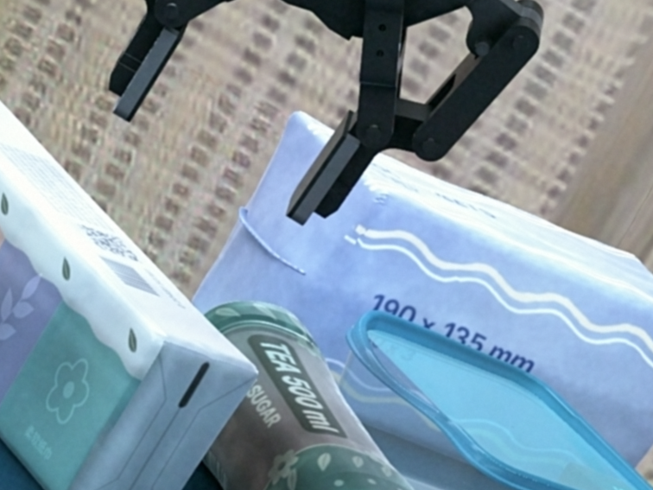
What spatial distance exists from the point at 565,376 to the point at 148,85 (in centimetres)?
45.3

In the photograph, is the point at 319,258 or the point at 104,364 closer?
the point at 104,364

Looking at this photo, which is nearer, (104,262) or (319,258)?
(104,262)

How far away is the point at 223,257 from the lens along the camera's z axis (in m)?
1.564

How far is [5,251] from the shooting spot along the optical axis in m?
1.283

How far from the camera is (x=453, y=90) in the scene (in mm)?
1134

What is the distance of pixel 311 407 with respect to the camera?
130.4cm

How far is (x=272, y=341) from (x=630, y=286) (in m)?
0.280

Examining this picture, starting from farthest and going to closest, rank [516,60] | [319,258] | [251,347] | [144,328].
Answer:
1. [319,258]
2. [251,347]
3. [144,328]
4. [516,60]

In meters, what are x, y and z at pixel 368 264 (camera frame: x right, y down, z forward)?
(0.018, 0.009, 1.490)

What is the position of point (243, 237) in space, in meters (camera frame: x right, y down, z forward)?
(-0.037, -0.003, 1.551)

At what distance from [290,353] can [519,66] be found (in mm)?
257

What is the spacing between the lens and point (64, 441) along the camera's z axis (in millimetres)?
1218

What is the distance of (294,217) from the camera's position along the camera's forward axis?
116.0 centimetres

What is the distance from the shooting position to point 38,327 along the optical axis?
49.26 inches

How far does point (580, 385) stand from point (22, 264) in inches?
14.46

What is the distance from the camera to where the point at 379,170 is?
60.34 inches
